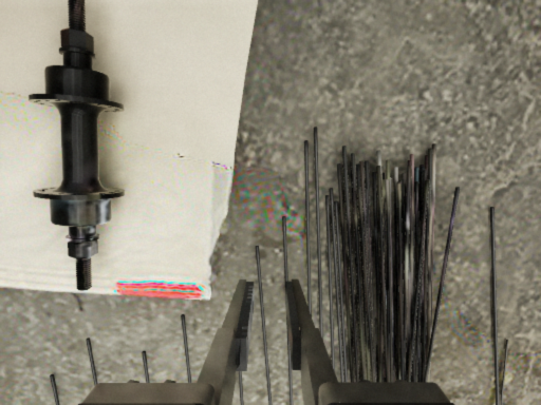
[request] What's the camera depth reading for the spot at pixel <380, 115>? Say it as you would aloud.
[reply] One hundred ninety-seven millimetres.
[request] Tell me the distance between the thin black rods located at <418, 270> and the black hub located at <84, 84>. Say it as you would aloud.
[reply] Two hundred four millimetres.
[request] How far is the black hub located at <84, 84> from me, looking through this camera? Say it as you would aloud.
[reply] One hundred sixty-one millimetres.
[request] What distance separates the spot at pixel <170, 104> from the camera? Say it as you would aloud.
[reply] One hundred ninety-three millimetres.
